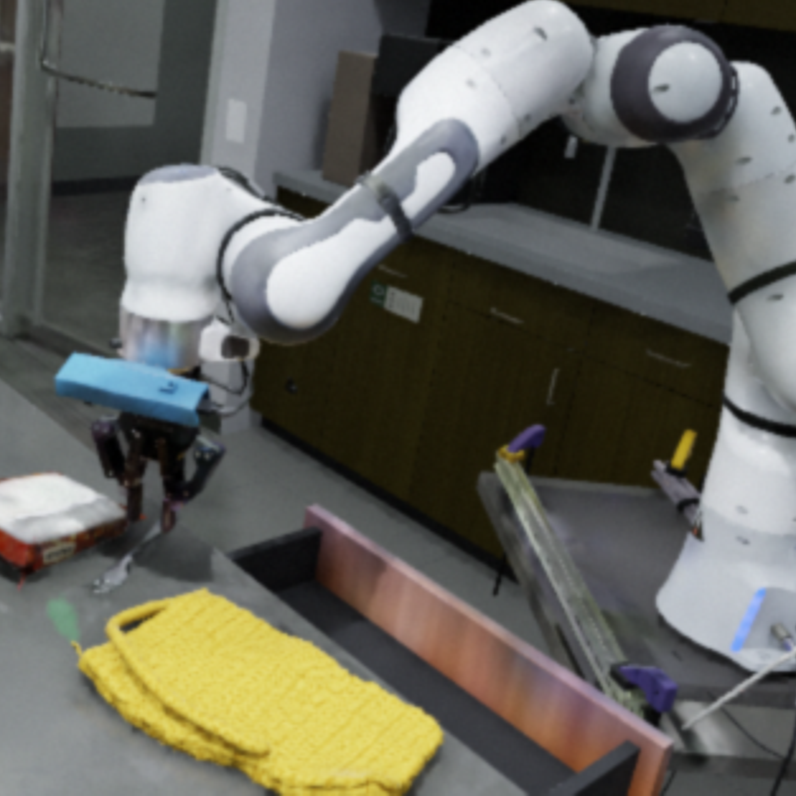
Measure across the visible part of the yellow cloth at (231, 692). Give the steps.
Real span ≈ 28.5 cm
Opposite edges: (106, 626), (409, 786)
Apparent span = √((409 - 106)² + (786 - 626)²) = 343 px
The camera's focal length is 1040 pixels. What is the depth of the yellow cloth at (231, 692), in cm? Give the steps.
Depth = focal length × real span / apparent span = 1040 × 28.5 / 343 = 86.4 cm
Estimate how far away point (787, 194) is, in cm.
98.7
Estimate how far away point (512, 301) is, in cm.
271.2
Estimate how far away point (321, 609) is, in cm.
124.8
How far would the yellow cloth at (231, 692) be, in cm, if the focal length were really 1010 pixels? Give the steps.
Depth = focal length × real span / apparent span = 1010 × 28.5 / 343 = 83.9 cm
